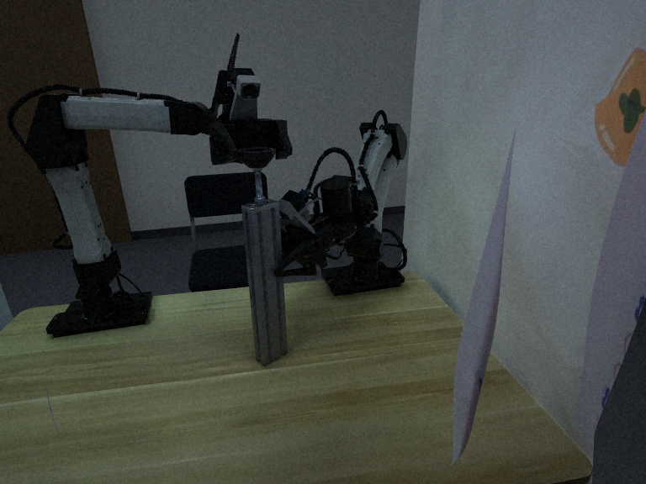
### I'd like the distance from the camera to the silver aluminium post at (270, 245). [cm]
Estimated at 66 centimetres.

### Need the closer of the spot at (94, 371) and the spot at (3, 455) to the camera.
The spot at (3, 455) is closest.

### Give me the range from the camera to the spot at (387, 429). [cm]
It's 59 centimetres away.

### i need the depth for the spot at (124, 481)
[cm]
That's 52 centimetres.

### which one is more distant the spot at (92, 335) or the spot at (321, 435)
The spot at (92, 335) is further away.

